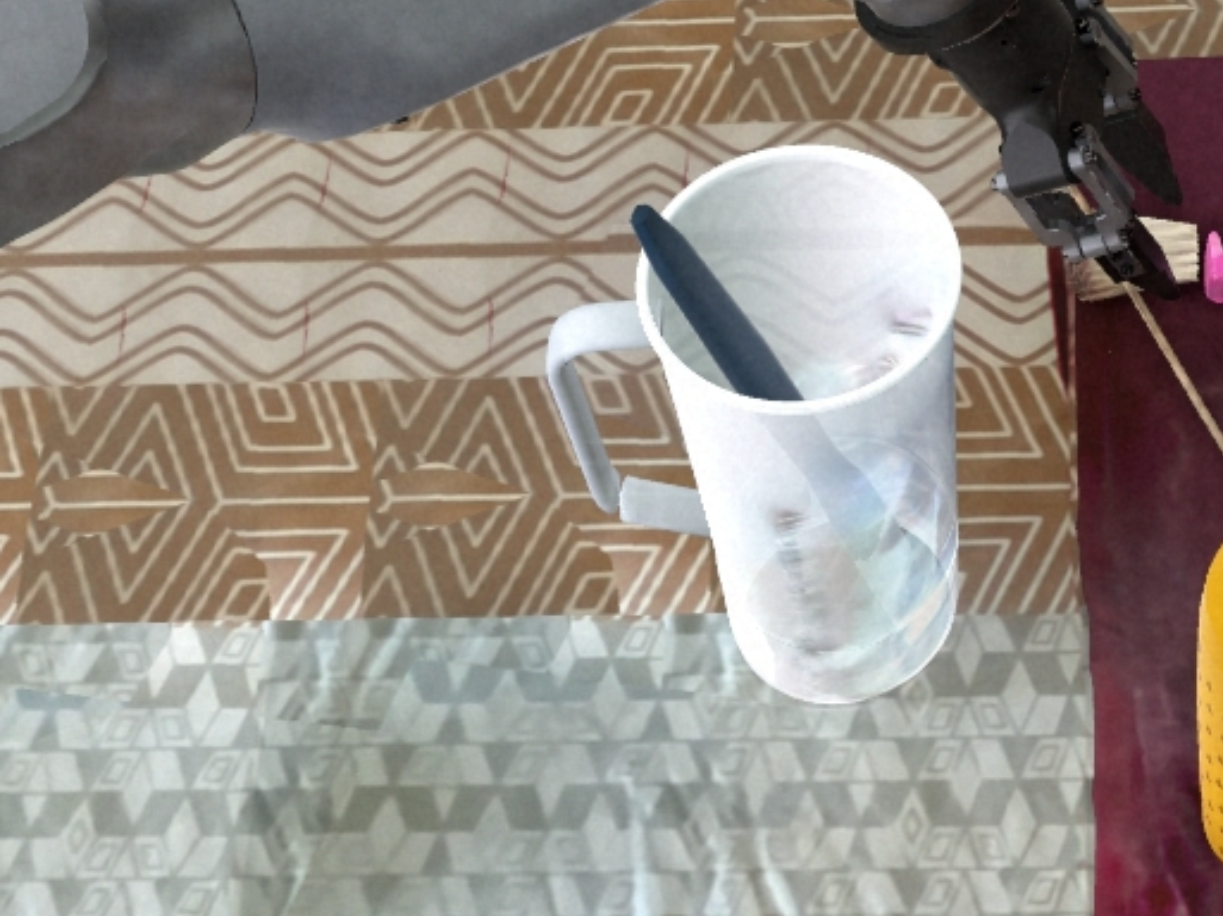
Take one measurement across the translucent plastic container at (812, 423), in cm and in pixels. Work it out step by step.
Real span ≈ 13.8 cm
Edge pixels: (562, 420), (955, 426)
Span in the image = √((955 − 562)² + (426 − 420)²) = 393 px
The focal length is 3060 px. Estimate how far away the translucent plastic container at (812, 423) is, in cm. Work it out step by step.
Depth = focal length × real span ÷ span in the image = 3060 × 13.8 ÷ 393 = 107.5 cm
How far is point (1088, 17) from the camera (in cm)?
118.8
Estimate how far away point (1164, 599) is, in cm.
118.1
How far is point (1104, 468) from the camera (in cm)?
121.3
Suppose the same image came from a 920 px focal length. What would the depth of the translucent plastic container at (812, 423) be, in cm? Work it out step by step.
Depth = focal length × real span ÷ span in the image = 920 × 13.8 ÷ 393 = 32.3 cm
